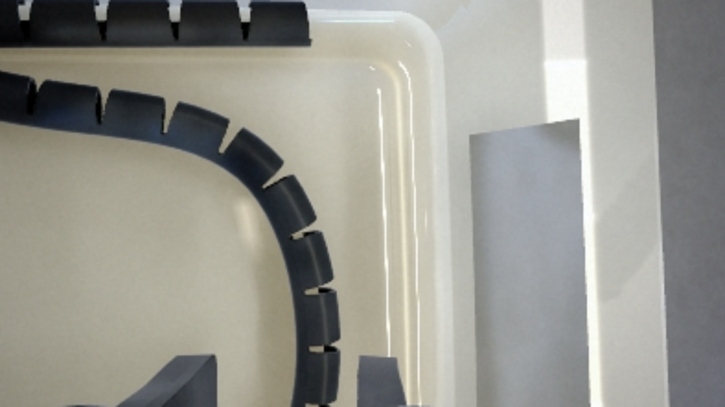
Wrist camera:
Euclidean distance the black segmented strip at <151, 17> to the black cable wrap at <208, 127> (mm): 27
distance point <57, 28> to point <297, 361> (mm): 91
direct distance point <236, 23>–point <308, 247> (mm): 53
depth at the black cable wrap at <208, 127> (mm): 160
viewer distance to point <57, 28> (mm): 154
